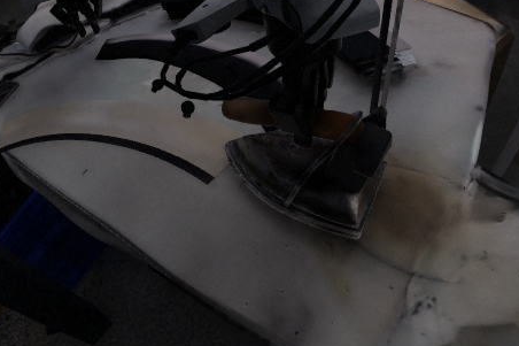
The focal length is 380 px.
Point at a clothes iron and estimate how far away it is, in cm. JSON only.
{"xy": [314, 178], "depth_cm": 45.6}
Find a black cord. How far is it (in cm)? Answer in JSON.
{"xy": [384, 35], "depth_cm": 47.0}
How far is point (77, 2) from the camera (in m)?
0.73
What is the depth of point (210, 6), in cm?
32.3
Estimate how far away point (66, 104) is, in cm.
77.9
